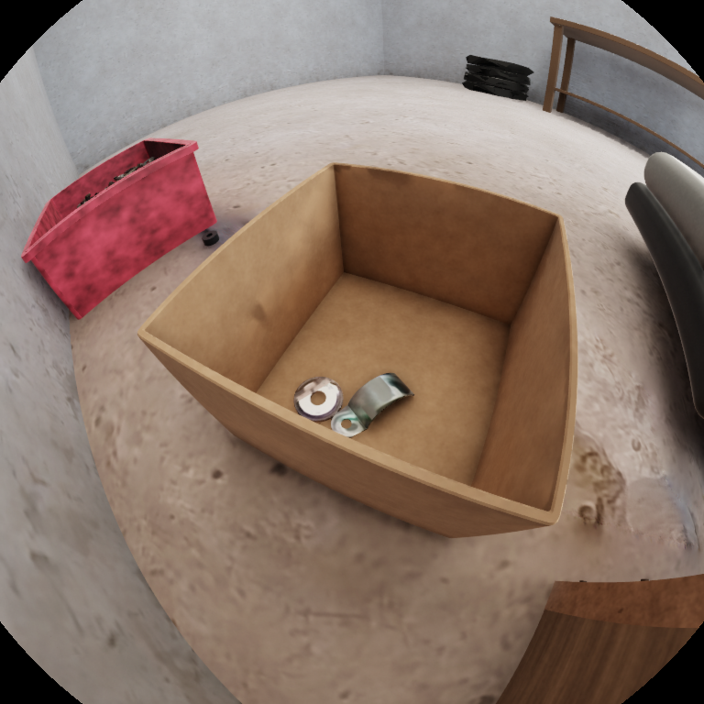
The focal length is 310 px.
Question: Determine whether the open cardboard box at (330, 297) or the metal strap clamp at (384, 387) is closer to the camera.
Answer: The metal strap clamp.

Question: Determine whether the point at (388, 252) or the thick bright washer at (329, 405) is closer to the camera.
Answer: The thick bright washer at (329, 405).

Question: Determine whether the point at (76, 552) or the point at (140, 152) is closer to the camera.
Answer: The point at (76, 552).

